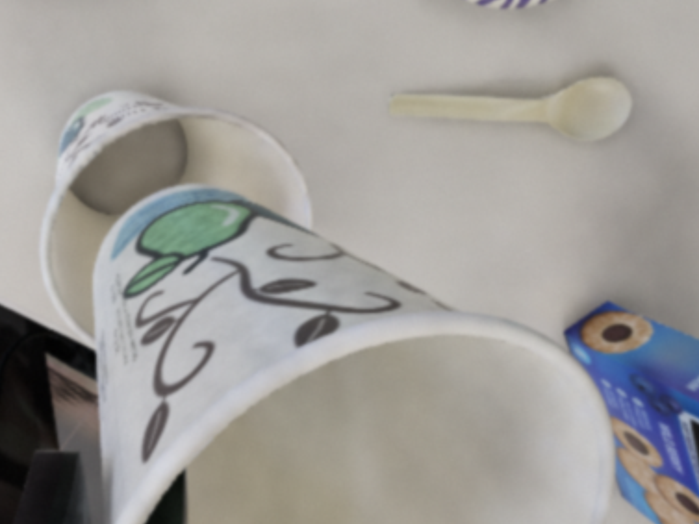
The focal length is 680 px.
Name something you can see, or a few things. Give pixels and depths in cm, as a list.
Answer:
- blue snack box [685, 411]: 43.2 cm
- spoon [588, 97]: 41.1 cm

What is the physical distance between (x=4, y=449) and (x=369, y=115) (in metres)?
0.598

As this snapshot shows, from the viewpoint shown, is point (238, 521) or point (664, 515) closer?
point (238, 521)

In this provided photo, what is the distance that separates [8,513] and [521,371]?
26.00 inches

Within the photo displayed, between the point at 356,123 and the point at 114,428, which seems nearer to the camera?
the point at 114,428

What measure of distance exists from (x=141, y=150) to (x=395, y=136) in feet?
0.447

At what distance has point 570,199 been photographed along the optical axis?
17.34 inches

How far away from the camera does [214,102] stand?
1.019 ft

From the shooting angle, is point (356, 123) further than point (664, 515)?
No

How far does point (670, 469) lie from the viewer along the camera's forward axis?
490 mm

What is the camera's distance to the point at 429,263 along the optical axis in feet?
1.350

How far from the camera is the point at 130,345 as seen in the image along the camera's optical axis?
0.401ft

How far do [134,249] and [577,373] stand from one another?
9.8cm

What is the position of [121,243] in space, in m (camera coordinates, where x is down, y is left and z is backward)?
(-0.005, 0.058, -0.167)

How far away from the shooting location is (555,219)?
442 mm

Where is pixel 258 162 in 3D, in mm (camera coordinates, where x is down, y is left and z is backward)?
(-36, 33, -240)

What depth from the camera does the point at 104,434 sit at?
11.9 cm

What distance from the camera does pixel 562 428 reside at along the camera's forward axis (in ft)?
0.421
